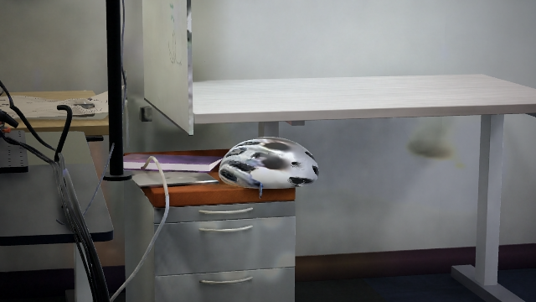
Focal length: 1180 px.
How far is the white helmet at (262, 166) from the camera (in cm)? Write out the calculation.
True size ~ 25.1 cm
Edges: (220, 178), (310, 153)
Size in pixels = sqrt((310 - 220)**2 + (178 - 153)**2) = 93 px
Depth = focal length * true size / size in pixels = 1180 * 25.1 / 93 = 318.5 cm
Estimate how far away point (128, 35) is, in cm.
393.1
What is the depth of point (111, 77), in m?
2.311
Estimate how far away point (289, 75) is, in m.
4.075
